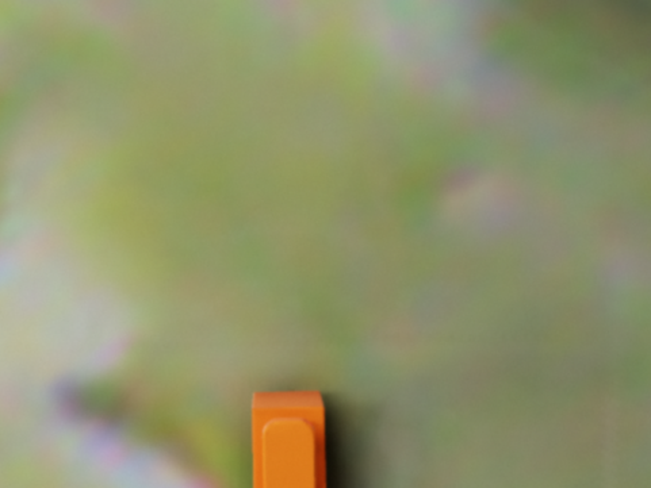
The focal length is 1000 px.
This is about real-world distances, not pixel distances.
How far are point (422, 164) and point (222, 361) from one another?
1.28 inches

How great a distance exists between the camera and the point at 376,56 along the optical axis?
0.115 meters

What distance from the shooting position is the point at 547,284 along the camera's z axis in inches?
4.63

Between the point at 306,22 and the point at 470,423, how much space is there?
0.050m

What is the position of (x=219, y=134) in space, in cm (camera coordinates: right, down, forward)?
(-1.2, -1.3, 11.5)

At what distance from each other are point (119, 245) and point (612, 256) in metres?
0.057

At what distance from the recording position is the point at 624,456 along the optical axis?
11.9cm

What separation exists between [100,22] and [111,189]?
0.019 meters

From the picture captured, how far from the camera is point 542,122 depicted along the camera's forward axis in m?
0.117

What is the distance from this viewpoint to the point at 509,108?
0.117 meters

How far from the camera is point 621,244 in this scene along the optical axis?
11.8 centimetres

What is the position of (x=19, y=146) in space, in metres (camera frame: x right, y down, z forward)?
(-0.035, -0.011, 0.114)

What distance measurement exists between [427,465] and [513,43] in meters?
0.050

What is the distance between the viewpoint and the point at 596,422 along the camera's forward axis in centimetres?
11.9

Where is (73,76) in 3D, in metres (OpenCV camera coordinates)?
(-0.029, -0.019, 0.114)

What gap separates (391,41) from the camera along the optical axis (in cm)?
11.5

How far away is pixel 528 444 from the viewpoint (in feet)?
0.388
